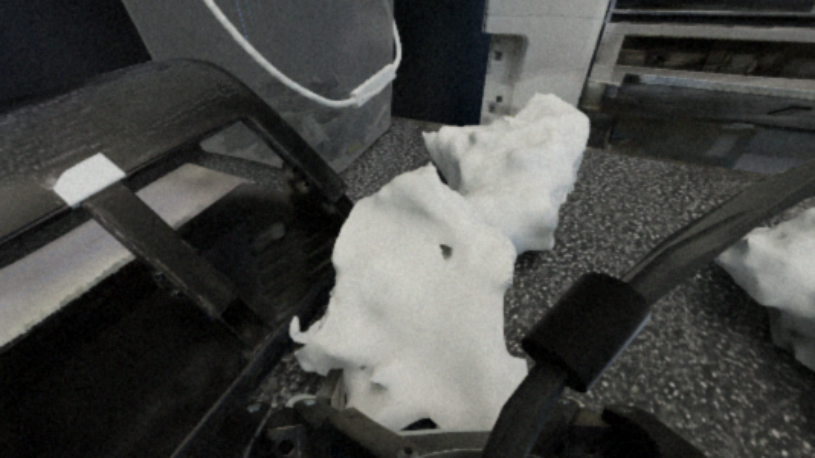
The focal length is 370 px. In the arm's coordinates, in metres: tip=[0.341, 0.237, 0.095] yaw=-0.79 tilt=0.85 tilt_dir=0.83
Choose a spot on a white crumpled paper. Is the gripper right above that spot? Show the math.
White crumpled paper: at (522, 162)
Spot straight below the gripper: (423, 387)
Gap right in the image ≈ 0.074 m
Gap up in the image ≈ 0.125 m
Image right, in the arm's axes = (cos(yaw), sin(yaw)) = (cos(-0.79), sin(-0.79)) = (0.704, -0.710)
Image up, in the arm's axes = (-sin(yaw), cos(yaw)) = (0.710, 0.704)
Move = gap right × image right + gap up × image up = 0.074 × (0.704, -0.710) + 0.125 × (0.710, 0.704) = (0.141, 0.035) m
Goal = tip + move = (0.341, 0.237) + (0.141, 0.035) = (0.482, 0.272) m
Length of the move = √(0.141² + 0.035²) = 0.145 m
Lined up (within 0.02 m)? 0.145 ≥ 0.02, so no
